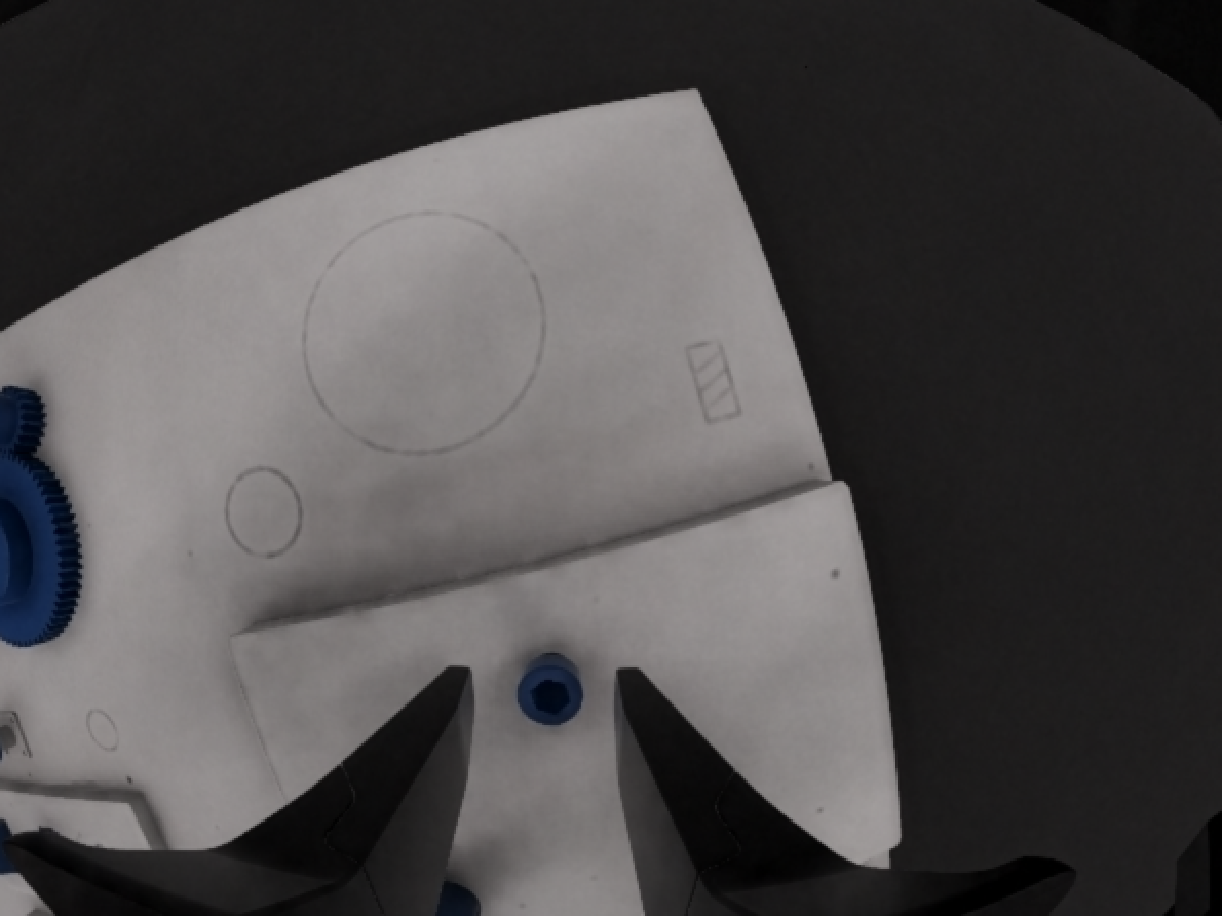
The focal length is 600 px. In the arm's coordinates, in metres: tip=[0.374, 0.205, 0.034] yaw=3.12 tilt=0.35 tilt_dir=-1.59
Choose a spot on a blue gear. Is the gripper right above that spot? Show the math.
Blue gear: at (7, 409)
Going straight down, the gripper lands at: (545, 673)
Gap right in the image ~ -0.164 m
Gap up in the image ~ 0.053 m
Image right, in the arm's axes = (cos(yaw), sin(yaw)) = (cos(3.12), sin(3.12)) = (-1.000, 0.022)
Image up, in the arm's axes = (-sin(yaw), cos(yaw)) = (-0.022, -1.000)
Move = gap right * image right + gap up * image up = -0.164 * (-1.000, 0.022) + 0.053 * (-0.022, -1.000) = (0.163, -0.057) m
New position = tip + move = (0.374, 0.205) + (0.163, -0.057) = (0.537, 0.148) m
Length of the move = sqrt(0.163**2 + (-0.057)**2) = 0.173 m
Lined up (within 0.02 m)? 0.173 >= 0.02, so no
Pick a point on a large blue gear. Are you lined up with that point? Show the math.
Large blue gear: at (27, 615)
Going straight down, the gripper lands at: (545, 673)
Gap right in the image ~ -0.161 m
Gap up in the image ~ -0.009 m (measured parallel to the ground, though from here the point appears above the landing spot)
Image right, in the arm's axes = (cos(yaw), sin(yaw)) = (cos(3.12), sin(3.12)) = (-1.000, 0.022)
Image up, in the arm's axes = (-sin(yaw), cos(yaw)) = (-0.022, -1.000)
Move = gap right * image right + gap up * image up = -0.161 * (-1.000, 0.022) + (-0.009) * (-0.022, -1.000) = (0.161, 0.005) m
New position = tip + move = (0.374, 0.205) + (0.161, 0.005) = (0.535, 0.210) m
Length of the move = sqrt(0.161**2 + 0.005**2) = 0.161 m
Lined up (within 0.02 m)? 0.161 >= 0.02, so no
